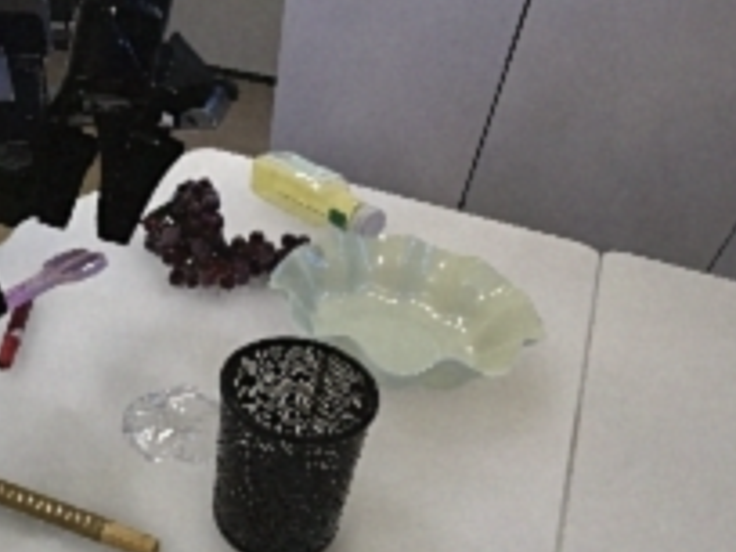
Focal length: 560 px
[request] I need the actual distance from the green wavy plate near column 449, row 344 to the clear plastic sheet near column 182, row 431, not the on-screen one.
[reply] 27.1 cm
[request] Which object lies further away from the lens, the black mesh pen holder near column 276, row 506 or the clear plastic sheet near column 182, row 431?
[reply] the clear plastic sheet
[request] What's the depth to the yellow bottle near column 276, row 178?
[reply] 73.3 cm
[request] Given the green wavy plate near column 449, row 344 and pixel column 106, row 182, return the one closer to the camera.
[reply] pixel column 106, row 182
[request] Verify: pixel column 373, row 460 has smaller depth from the camera than pixel column 539, row 19. True or false?
[reply] true
[request] Tell me the distance between the camera and pixel column 229, row 164.
[reply] 87.7 cm
[request] Need depth of pixel column 9, row 156 from the camera.
[reply] 66.2 cm
